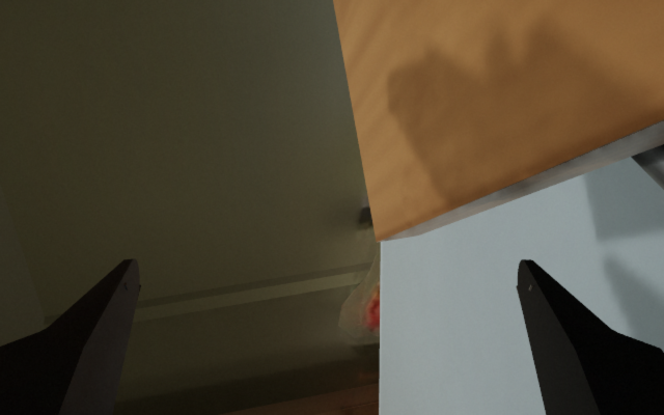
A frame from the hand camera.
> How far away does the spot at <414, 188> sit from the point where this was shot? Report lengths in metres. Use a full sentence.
In this image, the depth of the spot at <414, 188> is roughly 0.151m.
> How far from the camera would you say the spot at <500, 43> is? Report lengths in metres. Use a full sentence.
The camera sees the spot at <500, 43> at a depth of 0.101m.
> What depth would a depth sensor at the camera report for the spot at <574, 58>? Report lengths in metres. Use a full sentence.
The spot at <574, 58> appears at a camera distance of 0.083m.
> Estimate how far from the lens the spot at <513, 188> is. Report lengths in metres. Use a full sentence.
The image puts the spot at <513, 188> at a depth of 0.110m.
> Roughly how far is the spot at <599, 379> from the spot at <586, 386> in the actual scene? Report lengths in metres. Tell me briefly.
Straight-line distance, the spot at <599, 379> to the spot at <586, 386>: 0.002m.
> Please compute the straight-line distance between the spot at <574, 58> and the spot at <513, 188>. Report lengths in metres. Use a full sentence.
The distance separating the spot at <574, 58> and the spot at <513, 188> is roughly 0.030m.
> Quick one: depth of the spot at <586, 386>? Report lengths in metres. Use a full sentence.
From where the picture was taken, the spot at <586, 386> is about 0.103m away.
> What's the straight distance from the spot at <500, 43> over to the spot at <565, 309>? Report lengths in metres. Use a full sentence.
The spot at <565, 309> lies at a distance from the spot at <500, 43> of about 0.045m.
